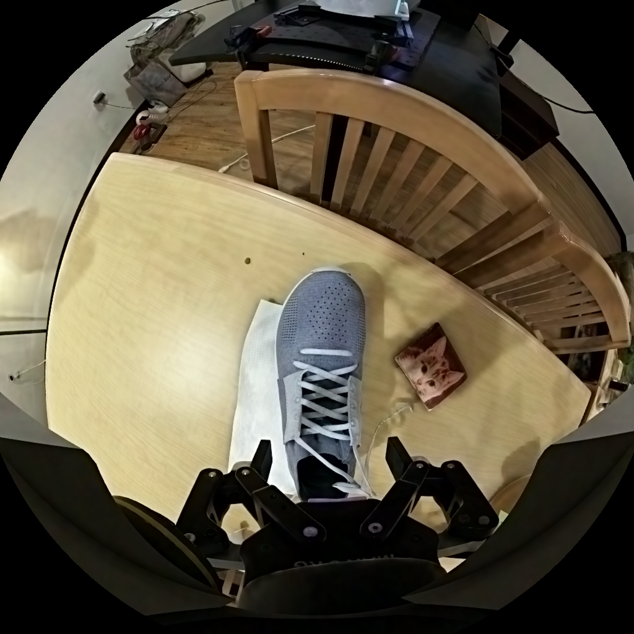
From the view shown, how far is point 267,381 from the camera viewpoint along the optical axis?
11.30 inches

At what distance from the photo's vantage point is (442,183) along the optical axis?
103.8 cm

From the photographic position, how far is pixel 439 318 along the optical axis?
0.288 meters

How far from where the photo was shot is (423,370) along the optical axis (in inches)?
11.07

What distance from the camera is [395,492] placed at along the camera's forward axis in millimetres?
87

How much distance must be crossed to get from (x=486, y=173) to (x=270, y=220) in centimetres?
30.2

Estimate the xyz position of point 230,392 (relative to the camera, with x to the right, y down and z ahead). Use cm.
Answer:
(-11.5, 10.0, 29.0)

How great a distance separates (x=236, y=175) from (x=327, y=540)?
1.345m

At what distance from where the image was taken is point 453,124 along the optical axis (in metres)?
0.185

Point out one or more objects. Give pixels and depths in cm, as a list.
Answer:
- chair [528,251]: 25.6 cm

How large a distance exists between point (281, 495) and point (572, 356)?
196.1 cm

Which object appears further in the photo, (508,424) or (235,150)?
(235,150)

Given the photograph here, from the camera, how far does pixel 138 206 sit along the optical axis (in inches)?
11.16

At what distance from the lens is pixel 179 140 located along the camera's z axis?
1.029 m

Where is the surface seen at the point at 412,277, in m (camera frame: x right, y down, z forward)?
(0.123, -0.051, 0.286)

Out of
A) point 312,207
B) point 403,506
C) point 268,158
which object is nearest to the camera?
point 403,506

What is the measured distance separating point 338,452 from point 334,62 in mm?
480
